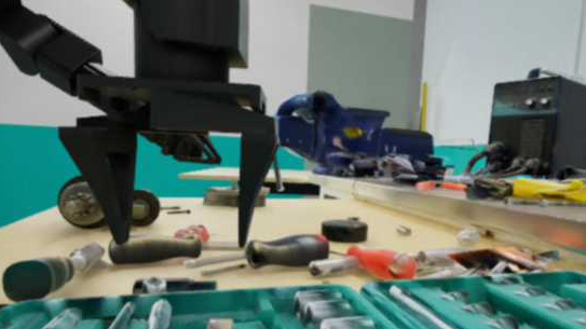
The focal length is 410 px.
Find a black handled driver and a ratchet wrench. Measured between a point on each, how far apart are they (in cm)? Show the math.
Black handled driver: at (293, 246), depth ≈ 37.2 cm
Ratchet wrench: at (45, 270), depth ≈ 23.5 cm
Offset in the image plane ≈ 13.1 cm
Depth offset = 37.2 - 23.5 = 13.7 cm
Total distance = sqrt(offset in the image plane^2 + depth offset^2) = sqrt(13.1^2 + 13.7^2) = 19.0 cm
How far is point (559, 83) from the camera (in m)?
1.224
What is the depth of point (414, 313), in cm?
24.3
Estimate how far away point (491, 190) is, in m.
0.616
